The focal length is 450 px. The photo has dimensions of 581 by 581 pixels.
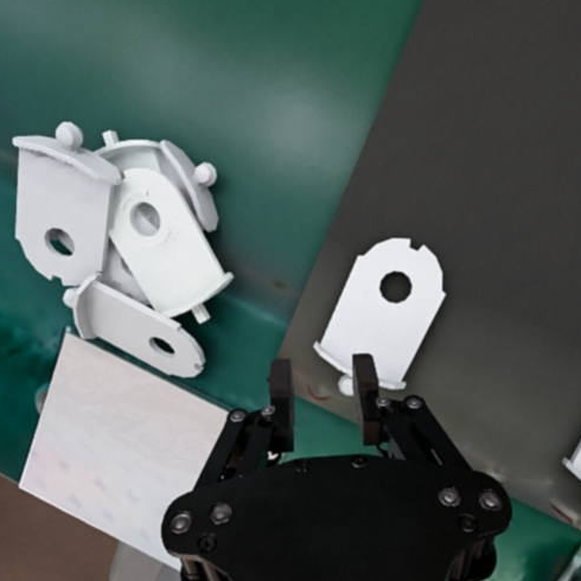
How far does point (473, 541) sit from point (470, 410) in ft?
0.592

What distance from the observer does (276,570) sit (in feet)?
0.325

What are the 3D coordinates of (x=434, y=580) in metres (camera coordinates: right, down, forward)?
(0.032, 0.065, 0.094)

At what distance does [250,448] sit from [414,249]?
0.173 meters

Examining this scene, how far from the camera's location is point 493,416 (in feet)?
0.871

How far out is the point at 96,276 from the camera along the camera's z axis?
281 mm

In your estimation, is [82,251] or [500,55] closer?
[500,55]

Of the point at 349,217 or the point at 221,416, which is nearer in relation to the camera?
the point at 349,217

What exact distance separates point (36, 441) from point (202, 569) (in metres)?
0.279

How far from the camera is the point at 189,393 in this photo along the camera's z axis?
309 millimetres

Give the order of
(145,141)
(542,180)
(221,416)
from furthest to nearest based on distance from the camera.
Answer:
(221,416) → (145,141) → (542,180)

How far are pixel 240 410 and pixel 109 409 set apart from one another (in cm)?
21.0

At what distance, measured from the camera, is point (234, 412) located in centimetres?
15.1

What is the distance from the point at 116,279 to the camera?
0.974 ft

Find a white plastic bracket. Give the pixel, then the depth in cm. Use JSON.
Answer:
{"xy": [104, 311], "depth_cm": 29.1}

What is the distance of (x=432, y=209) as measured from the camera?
264 mm

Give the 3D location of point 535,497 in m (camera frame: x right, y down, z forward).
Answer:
(0.153, 0.129, 0.264)

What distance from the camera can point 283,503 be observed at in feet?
0.376
